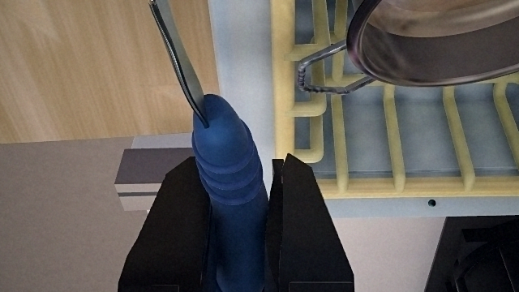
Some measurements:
how much further does the gripper need to advance to be level with the yellow dish rack near x=450, y=190
Reply in plain English.
=> 6.8 cm from the fingertips.
How far must the arm move sideways so the gripper is aligned with the yellow dish rack near x=450, y=190? Reply in plain English.
=> Approximately 8.9 cm to the right.
